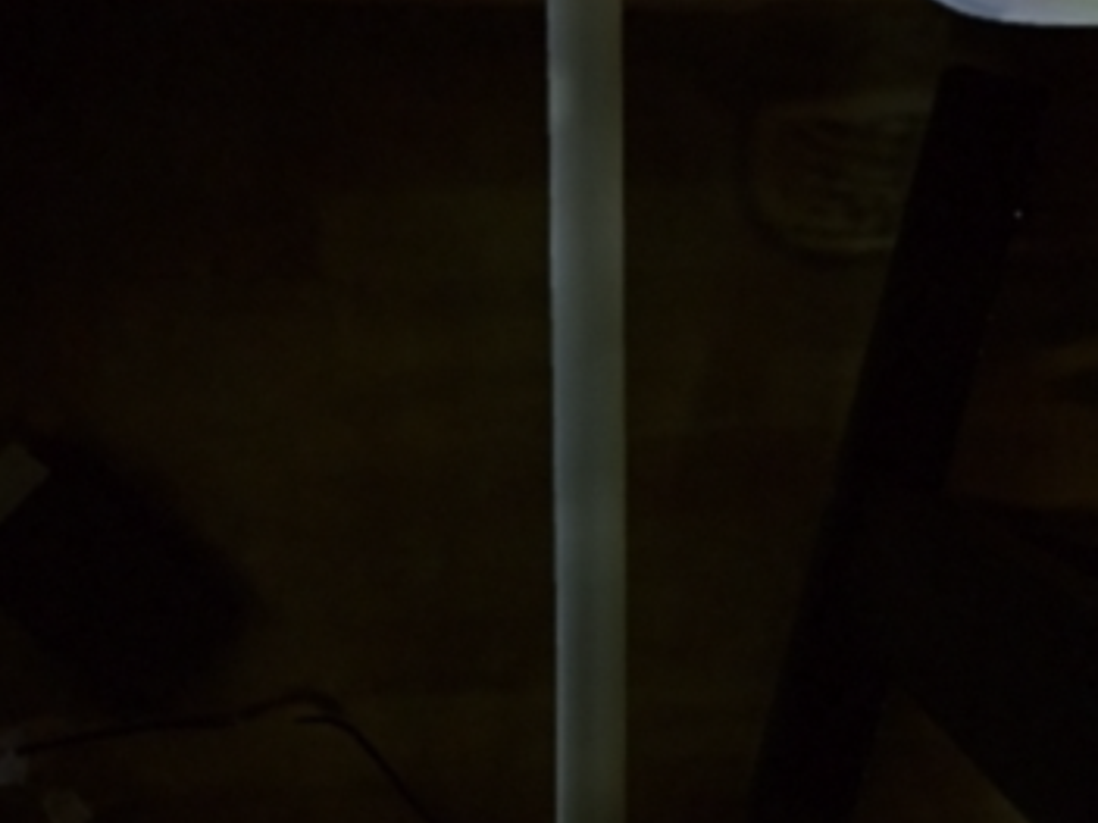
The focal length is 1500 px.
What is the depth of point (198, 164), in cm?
96.3
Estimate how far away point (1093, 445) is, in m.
1.06
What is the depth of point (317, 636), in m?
1.01
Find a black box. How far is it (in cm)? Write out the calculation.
Location: (123, 586)
Endpoints: (27, 628), (140, 515)
Apparent span = sqrt((140 - 27)**2 + (628 - 515)**2) = 160 px
Actual span ~ 10.0 cm
Depth = focal length * actual span / apparent span = 1500 * 10.0 / 160 = 93.8 cm
